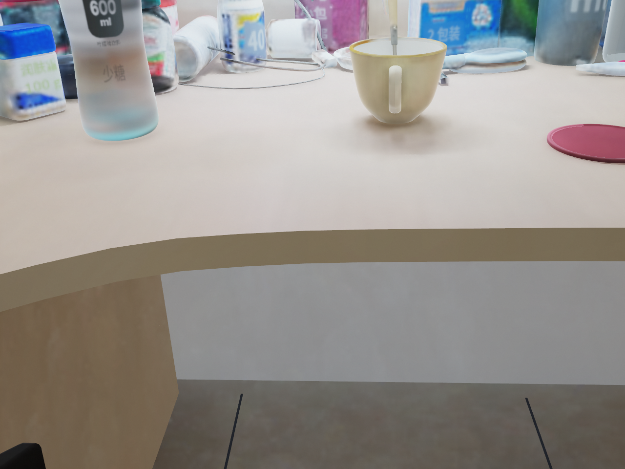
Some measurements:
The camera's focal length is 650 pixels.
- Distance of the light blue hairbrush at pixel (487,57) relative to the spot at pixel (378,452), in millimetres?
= 773
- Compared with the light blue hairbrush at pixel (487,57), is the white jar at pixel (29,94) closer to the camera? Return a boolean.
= True
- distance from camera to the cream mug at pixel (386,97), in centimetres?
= 59.8
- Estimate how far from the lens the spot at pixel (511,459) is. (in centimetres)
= 120.8
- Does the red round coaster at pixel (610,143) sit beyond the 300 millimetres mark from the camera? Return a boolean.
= True
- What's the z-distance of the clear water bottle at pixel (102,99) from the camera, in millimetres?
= 583
